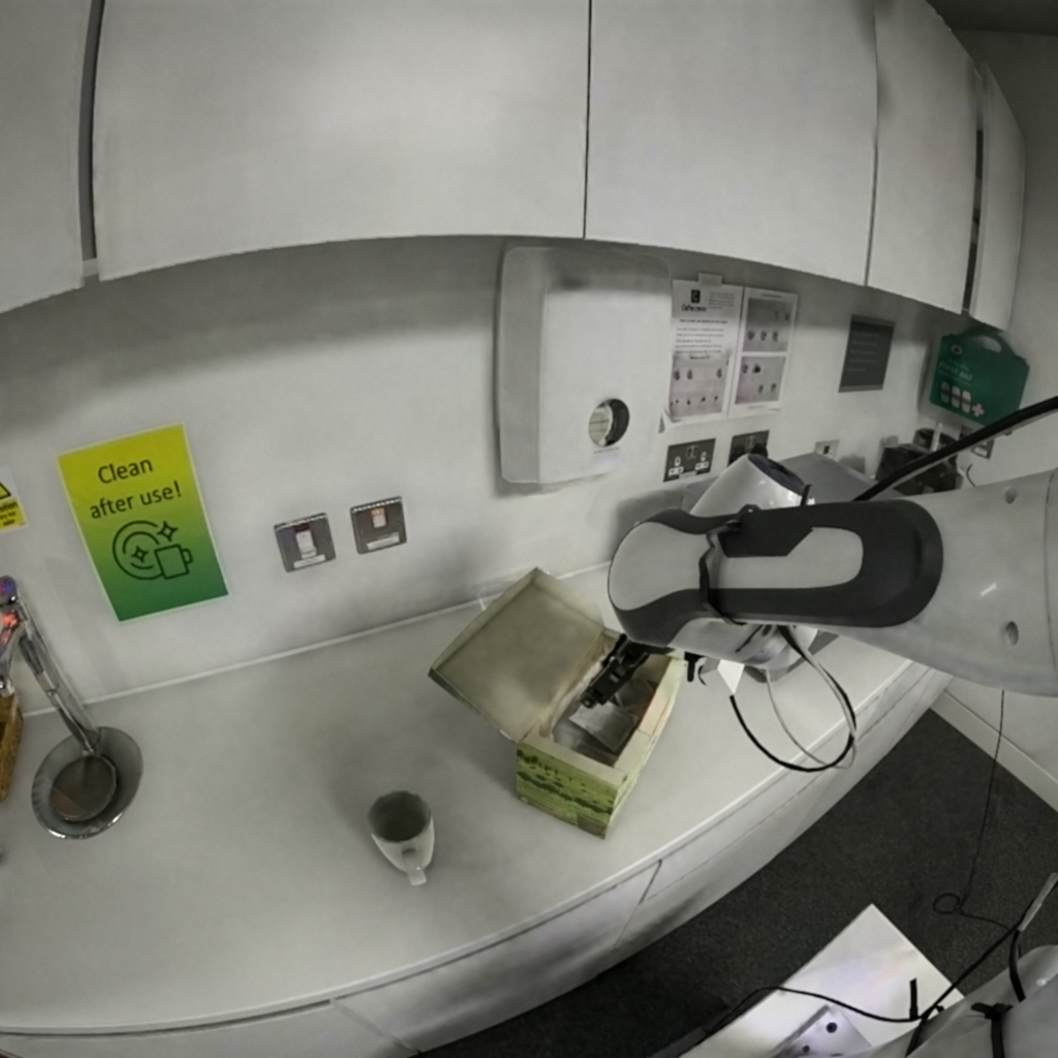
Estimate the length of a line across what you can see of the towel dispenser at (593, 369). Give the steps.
True size ≈ 26.6 cm
Edge pixels: (499, 365), (666, 373)
Size in pixels = sqrt((666 - 499)^2 + (373 - 365)^2) = 167 px
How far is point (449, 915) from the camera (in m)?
0.491
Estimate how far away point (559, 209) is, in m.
0.456
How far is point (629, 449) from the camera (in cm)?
85.0
